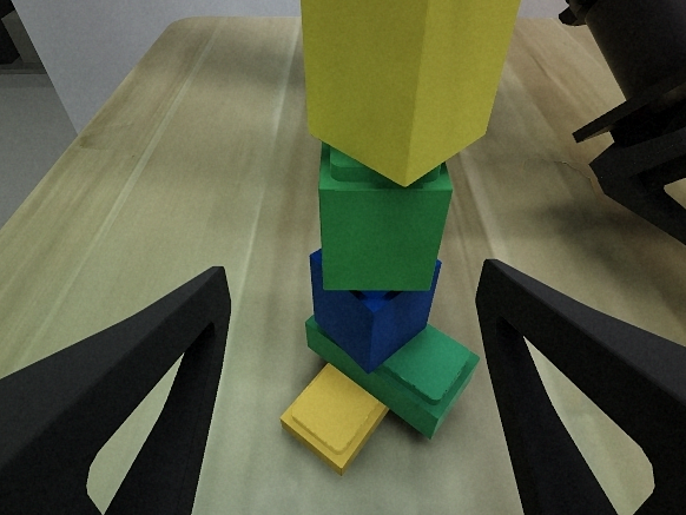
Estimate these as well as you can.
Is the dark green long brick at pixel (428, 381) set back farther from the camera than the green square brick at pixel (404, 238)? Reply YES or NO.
YES
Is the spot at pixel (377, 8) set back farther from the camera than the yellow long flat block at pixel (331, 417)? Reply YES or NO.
NO
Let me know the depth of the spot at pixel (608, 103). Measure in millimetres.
380mm
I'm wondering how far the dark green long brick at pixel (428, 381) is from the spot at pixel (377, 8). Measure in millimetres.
122mm
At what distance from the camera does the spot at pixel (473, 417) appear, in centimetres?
18.4cm
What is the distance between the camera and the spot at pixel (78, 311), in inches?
8.7in
